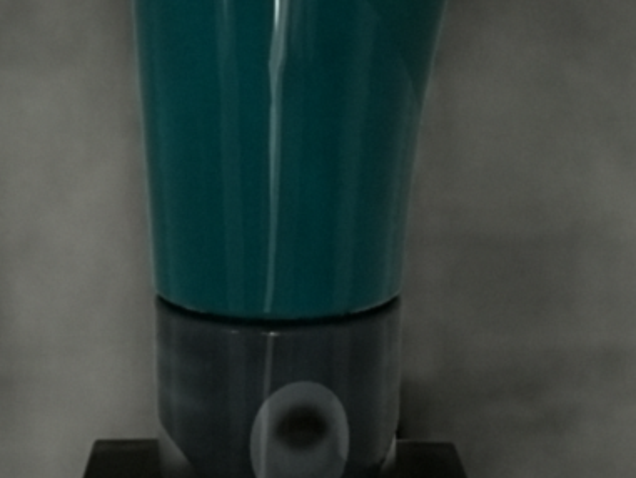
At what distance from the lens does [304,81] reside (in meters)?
0.074

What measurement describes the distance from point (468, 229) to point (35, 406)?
1.56 inches

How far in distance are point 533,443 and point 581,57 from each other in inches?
1.30

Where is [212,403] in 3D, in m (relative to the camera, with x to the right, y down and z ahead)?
(-0.007, 0.010, 0.080)

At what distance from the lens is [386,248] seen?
0.264 ft

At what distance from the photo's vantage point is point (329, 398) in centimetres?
8.0

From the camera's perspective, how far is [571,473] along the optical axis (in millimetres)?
114

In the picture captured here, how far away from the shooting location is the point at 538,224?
10.9 cm

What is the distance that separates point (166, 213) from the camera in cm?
8.0

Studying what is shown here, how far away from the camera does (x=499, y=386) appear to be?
112 mm

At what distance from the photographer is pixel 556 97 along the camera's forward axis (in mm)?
107

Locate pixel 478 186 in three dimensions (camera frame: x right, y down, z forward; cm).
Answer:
(1.3, -0.4, 10.8)

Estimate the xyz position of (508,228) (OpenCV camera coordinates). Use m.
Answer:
(0.016, -0.001, 0.109)

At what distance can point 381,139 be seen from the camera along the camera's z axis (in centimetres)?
7.8

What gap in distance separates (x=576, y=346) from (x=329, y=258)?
41mm
